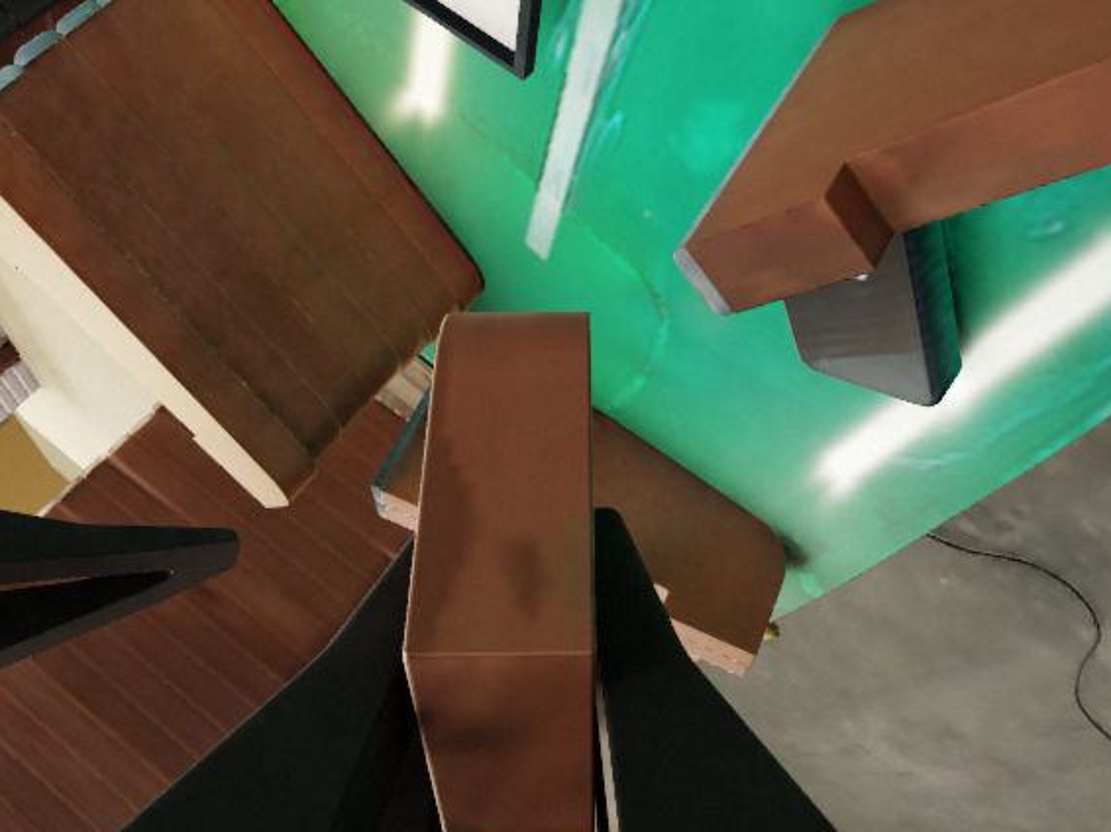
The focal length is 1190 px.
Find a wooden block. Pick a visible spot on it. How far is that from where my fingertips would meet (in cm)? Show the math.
Where the fingertips would meet: pixel (526, 545), depth ≈ 14.1 cm
Wooden block: pixel (507, 373), depth ≈ 11.4 cm
Ahead = object depth - fingertip depth = 11.4 - 14.1 = -2.7 cm
Right of the fingertips ≈ 0.0 cm
Down from the fingertips ≈ -2.2 cm
Distance = sqrt(ahead^2 + right^2 + down^2) = sqrt((-2.7)^2 + 0.0^2 + (-2.2)^2) = 3.5 cm
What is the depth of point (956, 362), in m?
0.298
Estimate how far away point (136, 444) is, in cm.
59.8
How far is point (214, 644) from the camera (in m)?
0.551
